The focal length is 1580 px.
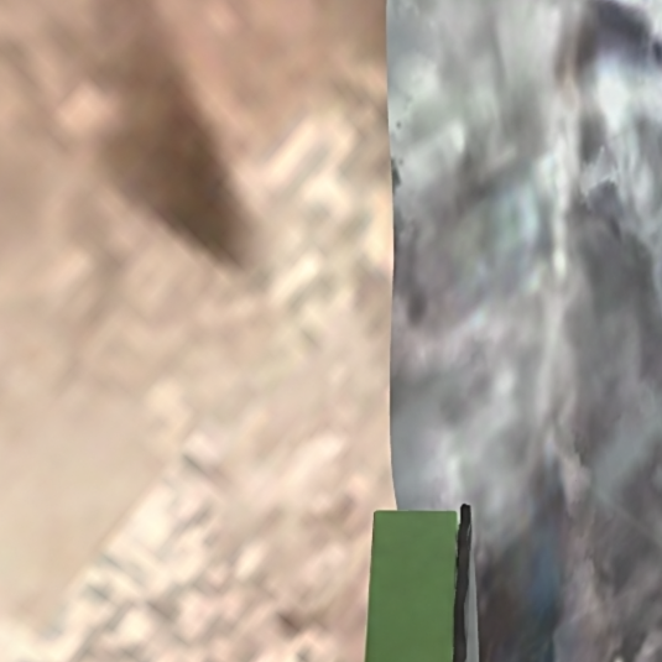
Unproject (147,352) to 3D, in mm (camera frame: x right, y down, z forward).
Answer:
(-23, 3, 205)

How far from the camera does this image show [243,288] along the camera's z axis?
211 millimetres

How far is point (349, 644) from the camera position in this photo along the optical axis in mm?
239

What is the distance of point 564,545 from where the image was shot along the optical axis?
202 millimetres

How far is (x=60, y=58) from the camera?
0.615ft

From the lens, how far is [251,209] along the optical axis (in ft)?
0.683

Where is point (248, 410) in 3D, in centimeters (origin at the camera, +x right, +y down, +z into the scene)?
(-1.1, 1.1, 21.6)

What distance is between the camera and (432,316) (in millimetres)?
177

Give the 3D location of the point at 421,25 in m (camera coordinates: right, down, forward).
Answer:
(0.010, -0.032, 0.168)

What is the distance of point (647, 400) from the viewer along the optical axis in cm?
20.5

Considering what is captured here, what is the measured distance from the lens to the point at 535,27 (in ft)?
0.588

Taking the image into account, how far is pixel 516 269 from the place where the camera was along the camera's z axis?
0.185 m
